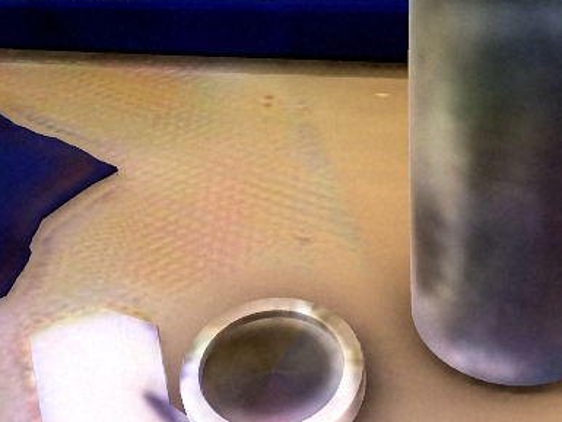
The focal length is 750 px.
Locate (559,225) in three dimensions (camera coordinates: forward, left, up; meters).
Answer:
(0.169, -0.063, -0.003)

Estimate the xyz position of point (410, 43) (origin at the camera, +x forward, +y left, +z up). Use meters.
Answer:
(0.170, -0.030, 0.039)

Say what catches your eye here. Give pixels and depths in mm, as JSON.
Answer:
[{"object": "small tape roll", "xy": [310, 383], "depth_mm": 212}, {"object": "white scrap", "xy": [114, 358], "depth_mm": 232}]

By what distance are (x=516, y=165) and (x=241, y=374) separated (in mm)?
101

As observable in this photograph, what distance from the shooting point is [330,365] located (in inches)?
8.48

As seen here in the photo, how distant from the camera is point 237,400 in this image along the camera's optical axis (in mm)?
210

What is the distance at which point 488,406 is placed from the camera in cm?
20.7

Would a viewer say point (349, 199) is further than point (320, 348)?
Yes

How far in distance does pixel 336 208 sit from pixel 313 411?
9.3 cm

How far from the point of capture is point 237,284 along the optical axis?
253 mm

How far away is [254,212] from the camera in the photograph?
28.1cm

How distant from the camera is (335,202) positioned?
281 millimetres

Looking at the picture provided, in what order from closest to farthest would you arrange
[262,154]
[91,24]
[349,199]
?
[349,199], [262,154], [91,24]

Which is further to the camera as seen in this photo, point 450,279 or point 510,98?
point 450,279

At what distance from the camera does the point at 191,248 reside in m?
0.269

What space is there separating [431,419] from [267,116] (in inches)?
6.57

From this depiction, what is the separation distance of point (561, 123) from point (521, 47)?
0.063 feet

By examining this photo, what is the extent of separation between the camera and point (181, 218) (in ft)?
0.930
